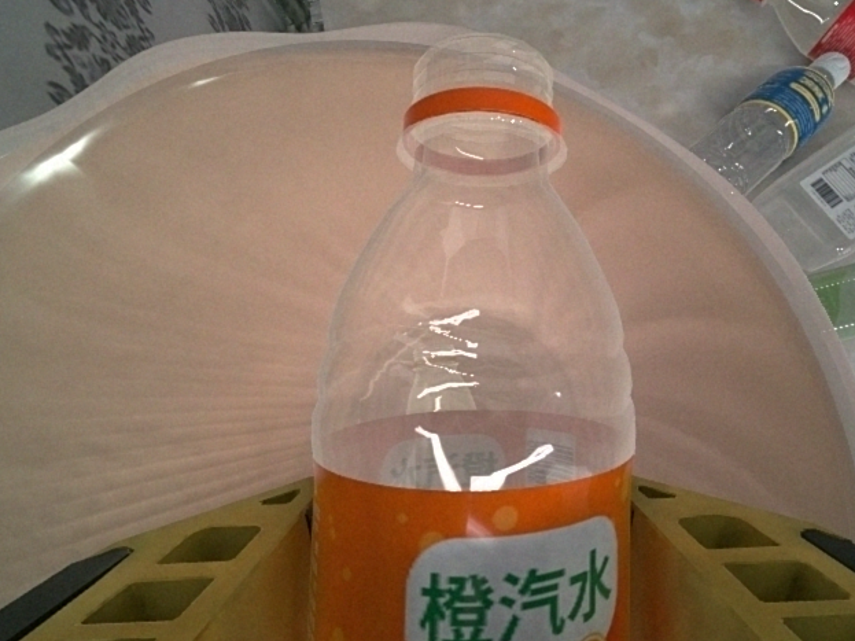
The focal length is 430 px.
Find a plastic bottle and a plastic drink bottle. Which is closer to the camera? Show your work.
Plastic bottle: pixel (492, 490), depth: about 5.3 cm
Plastic drink bottle: pixel (744, 155), depth: about 34.1 cm
Depths: 5.3 < 34.1
Closer: plastic bottle
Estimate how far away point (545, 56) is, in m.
0.443
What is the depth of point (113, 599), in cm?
5.2
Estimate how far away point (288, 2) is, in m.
0.521
